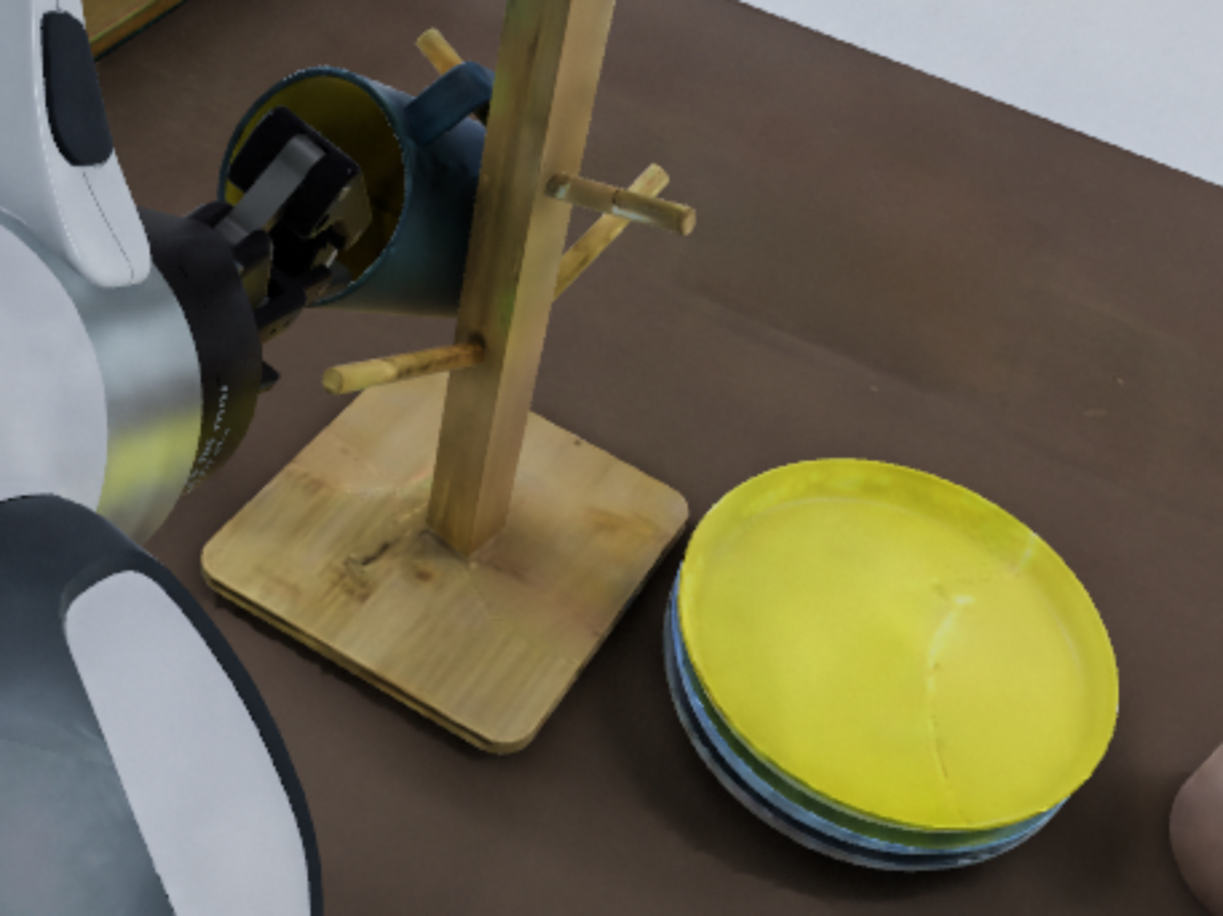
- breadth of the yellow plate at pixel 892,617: 187 mm
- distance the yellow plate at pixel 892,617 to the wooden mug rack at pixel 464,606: 181 mm
